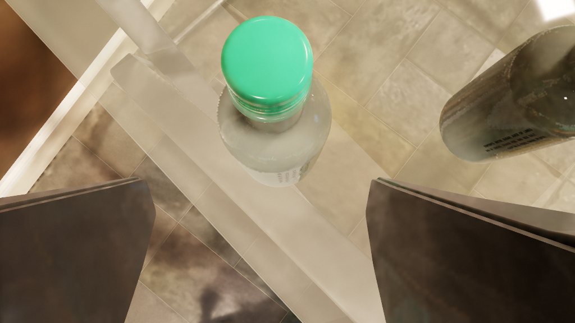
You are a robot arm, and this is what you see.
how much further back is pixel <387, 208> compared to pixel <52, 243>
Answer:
21 mm
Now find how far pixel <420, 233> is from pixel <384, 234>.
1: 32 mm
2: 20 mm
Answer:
2: 20 mm
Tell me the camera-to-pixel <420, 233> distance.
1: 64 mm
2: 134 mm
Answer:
1: 64 mm
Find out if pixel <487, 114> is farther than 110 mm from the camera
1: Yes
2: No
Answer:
1: Yes
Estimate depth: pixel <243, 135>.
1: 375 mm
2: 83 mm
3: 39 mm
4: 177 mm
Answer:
4: 177 mm
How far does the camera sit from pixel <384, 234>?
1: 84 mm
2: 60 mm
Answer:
1: 84 mm
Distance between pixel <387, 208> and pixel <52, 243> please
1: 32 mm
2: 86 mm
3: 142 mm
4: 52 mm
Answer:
4: 52 mm
